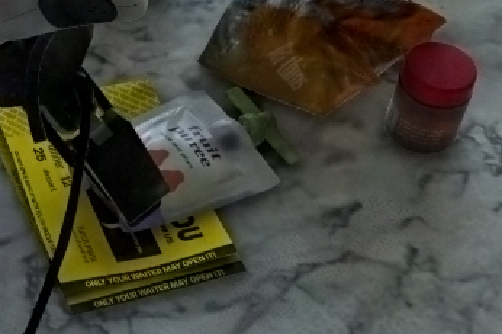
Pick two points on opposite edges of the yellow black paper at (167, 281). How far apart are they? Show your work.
Physical span ≈ 10.3 cm
Edges: (67, 301), (244, 266)
Apparent span = sqrt((244 - 67)^2 + (301 - 266)^2) = 180 px
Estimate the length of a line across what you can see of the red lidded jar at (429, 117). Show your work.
Physical span ≈ 4.5 cm
Edges: (389, 104), (459, 127)
Apparent span = sqrt((459 - 389)^2 + (127 - 104)^2) = 74 px
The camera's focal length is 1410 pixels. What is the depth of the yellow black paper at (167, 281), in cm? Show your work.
Depth = focal length * physical span / apparent span = 1410 * 10.3 / 180 = 80.7 cm
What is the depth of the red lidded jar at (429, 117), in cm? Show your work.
Depth = focal length * physical span / apparent span = 1410 * 4.5 / 74 = 85.7 cm
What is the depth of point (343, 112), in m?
0.877
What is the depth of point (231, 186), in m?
0.814
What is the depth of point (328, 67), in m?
0.832
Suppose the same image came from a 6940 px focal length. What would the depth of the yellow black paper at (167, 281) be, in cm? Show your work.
Depth = focal length * physical span / apparent span = 6940 * 10.3 / 180 = 397.1 cm
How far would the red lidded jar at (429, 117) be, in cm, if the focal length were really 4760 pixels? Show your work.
Depth = focal length * physical span / apparent span = 4760 * 4.5 / 74 = 289.5 cm
